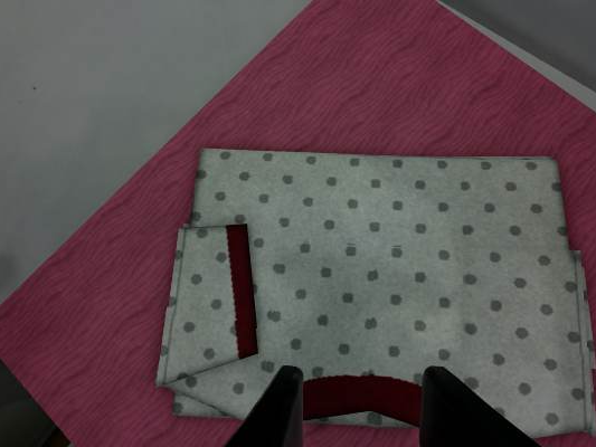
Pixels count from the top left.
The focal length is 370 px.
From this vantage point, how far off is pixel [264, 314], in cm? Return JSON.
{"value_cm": 28.6}
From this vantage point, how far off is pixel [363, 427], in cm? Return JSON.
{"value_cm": 27.1}
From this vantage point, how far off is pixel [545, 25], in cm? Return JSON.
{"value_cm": 38.4}
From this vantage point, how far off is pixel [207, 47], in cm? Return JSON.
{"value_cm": 44.0}
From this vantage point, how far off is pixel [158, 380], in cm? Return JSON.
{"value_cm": 28.2}
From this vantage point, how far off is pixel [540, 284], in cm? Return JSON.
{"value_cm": 26.6}
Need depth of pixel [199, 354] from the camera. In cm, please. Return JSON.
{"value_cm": 28.1}
